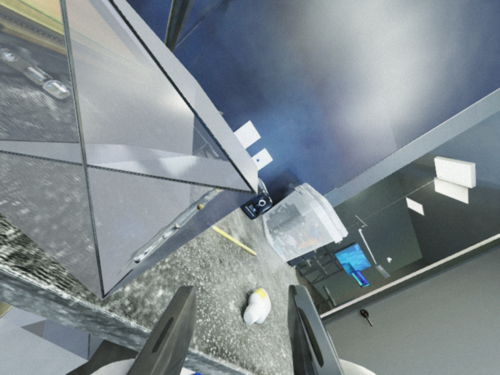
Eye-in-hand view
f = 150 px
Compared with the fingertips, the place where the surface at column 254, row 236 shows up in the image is higher.
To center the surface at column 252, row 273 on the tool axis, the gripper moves 1 centimeter to the right and 17 centimeters down.
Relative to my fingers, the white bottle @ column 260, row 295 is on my right.
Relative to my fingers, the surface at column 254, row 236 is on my right.
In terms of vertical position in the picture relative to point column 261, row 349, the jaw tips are further up.
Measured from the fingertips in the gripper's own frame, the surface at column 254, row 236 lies 2 centimeters to the right, 15 centimeters down and 40 centimeters forward.
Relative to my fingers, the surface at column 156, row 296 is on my left.
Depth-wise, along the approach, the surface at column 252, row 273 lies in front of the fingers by 25 centimeters.
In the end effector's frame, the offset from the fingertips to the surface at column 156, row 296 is 9 centimeters to the left, 6 centimeters down and 7 centimeters forward.
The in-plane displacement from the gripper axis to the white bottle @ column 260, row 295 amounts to 2 centimeters to the right and 16 centimeters down.
